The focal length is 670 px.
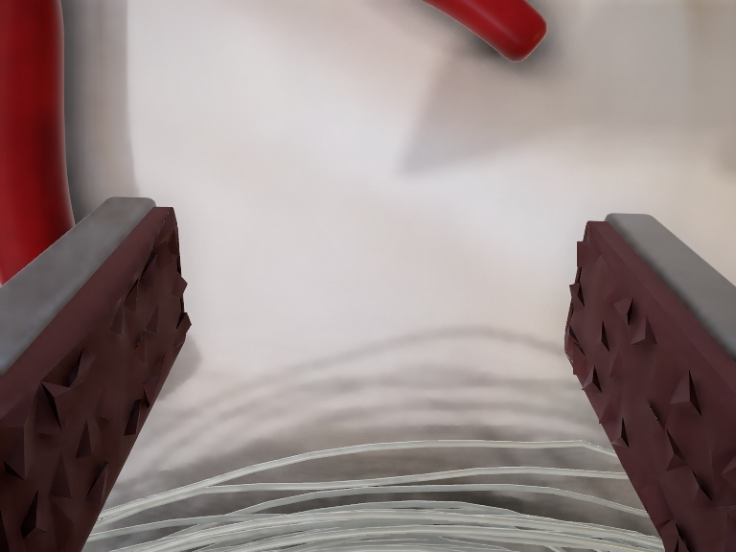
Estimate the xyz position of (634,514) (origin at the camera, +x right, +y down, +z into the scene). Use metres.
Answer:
(0.045, 0.040, 0.113)

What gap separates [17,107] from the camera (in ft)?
0.335

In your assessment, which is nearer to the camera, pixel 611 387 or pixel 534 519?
pixel 611 387

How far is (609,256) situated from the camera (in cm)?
6.6

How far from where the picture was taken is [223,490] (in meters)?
0.096

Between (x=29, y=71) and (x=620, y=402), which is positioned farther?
(x=29, y=71)

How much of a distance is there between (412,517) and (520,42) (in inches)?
2.99

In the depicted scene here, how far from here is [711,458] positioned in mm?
45

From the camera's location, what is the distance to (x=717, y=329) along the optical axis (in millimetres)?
50

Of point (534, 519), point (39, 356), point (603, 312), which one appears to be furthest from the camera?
point (534, 519)

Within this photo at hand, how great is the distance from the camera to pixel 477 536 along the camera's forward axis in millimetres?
101

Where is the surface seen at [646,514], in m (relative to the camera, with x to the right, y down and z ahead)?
(0.047, 0.040, 0.113)

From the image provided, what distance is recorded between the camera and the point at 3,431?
0.128ft

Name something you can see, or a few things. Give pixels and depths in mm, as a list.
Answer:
- silver wire coil (340, 538): 97 mm

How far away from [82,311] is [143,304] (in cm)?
1.2

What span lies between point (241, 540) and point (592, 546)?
5.4 centimetres

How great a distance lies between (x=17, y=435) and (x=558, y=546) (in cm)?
8.8

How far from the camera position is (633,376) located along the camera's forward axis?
59 millimetres
